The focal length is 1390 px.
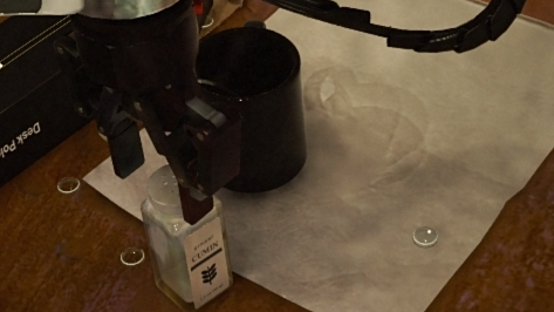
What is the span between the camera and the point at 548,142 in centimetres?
105.8

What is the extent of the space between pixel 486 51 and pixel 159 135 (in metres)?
0.395

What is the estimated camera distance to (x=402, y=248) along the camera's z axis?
3.256 feet

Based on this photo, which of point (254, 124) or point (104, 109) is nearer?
point (104, 109)

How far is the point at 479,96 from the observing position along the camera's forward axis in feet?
3.613

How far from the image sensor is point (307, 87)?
1124mm

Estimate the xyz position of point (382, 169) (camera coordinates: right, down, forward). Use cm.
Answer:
(7.9, 1.0, 105.1)

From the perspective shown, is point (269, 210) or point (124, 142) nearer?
point (124, 142)

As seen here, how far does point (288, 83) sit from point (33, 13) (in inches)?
10.37

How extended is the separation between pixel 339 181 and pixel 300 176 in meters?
0.030

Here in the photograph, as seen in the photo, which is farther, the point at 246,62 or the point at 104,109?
the point at 246,62

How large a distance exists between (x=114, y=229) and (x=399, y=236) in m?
0.211

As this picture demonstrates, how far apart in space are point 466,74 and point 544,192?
0.141 meters

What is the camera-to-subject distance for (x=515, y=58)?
113.0 cm

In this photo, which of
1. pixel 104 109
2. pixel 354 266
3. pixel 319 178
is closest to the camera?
pixel 104 109

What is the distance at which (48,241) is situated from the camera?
102.5 cm

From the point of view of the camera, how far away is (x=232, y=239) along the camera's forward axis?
3.311ft

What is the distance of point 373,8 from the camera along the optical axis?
119.0cm

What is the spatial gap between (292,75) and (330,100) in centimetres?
12.8

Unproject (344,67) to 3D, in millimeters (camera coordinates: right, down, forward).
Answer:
(55, -72, 1138)

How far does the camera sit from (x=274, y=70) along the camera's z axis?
1048 mm

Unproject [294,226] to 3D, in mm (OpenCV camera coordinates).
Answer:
(13, 52, 1015)

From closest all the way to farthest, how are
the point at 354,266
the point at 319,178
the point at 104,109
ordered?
the point at 104,109 < the point at 354,266 < the point at 319,178
